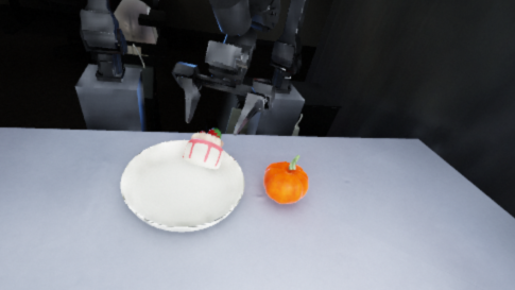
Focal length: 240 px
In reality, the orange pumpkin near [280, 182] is 8 centimetres wide.
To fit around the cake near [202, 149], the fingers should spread 6 centimetres.
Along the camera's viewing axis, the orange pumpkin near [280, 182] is 40 centimetres out.
